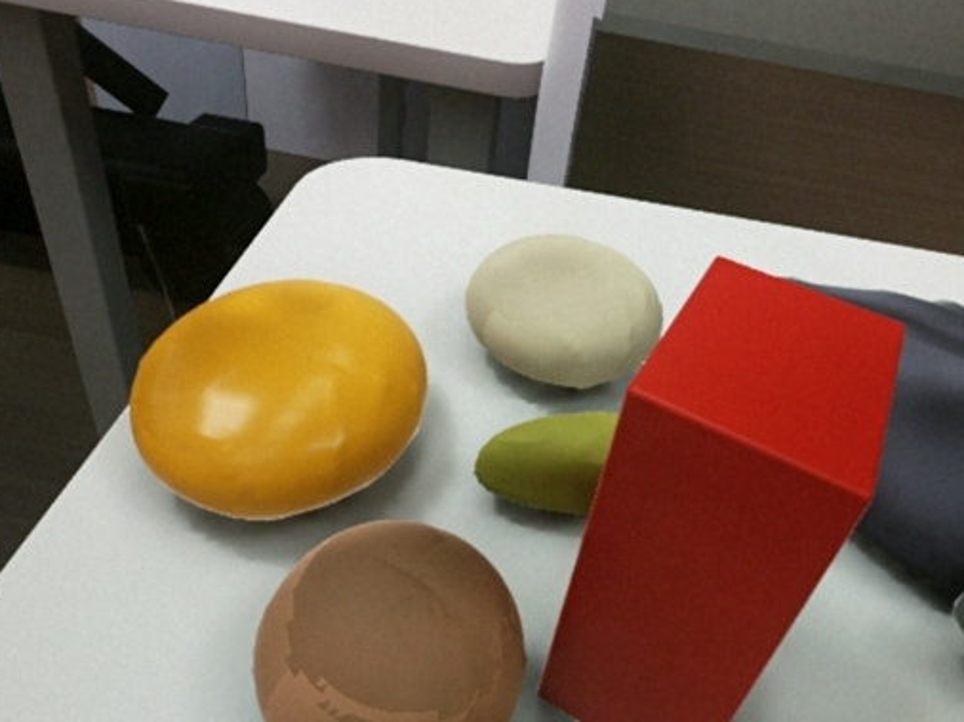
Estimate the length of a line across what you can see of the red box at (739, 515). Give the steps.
Real size ≈ 3.6 cm
Opposite edges: (602, 474), (843, 546)
Size in the image = √((843 - 602)² + (546 - 474)²) = 252 px
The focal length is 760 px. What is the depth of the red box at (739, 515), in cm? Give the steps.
Depth = focal length · real size / size in the image = 760 · 3.6 / 252 = 10.9 cm
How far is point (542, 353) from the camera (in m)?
0.23
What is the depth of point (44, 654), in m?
0.16
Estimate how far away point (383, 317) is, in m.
0.22
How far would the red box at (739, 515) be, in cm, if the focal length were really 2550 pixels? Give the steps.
Depth = focal length · real size / size in the image = 2550 · 3.6 / 252 = 36.4 cm
